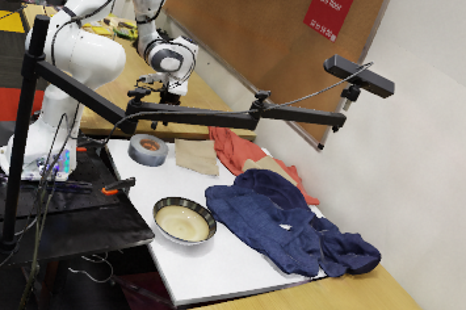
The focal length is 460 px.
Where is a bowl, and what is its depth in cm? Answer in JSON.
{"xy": [183, 212], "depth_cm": 141.1}
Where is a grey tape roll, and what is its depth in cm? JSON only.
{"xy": [155, 155], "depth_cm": 161.2}
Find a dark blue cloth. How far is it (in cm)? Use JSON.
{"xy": [272, 212], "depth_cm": 146.5}
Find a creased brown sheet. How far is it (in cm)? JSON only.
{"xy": [185, 158], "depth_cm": 175.4}
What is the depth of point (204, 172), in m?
1.697
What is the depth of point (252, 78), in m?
2.204
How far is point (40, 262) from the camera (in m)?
0.972
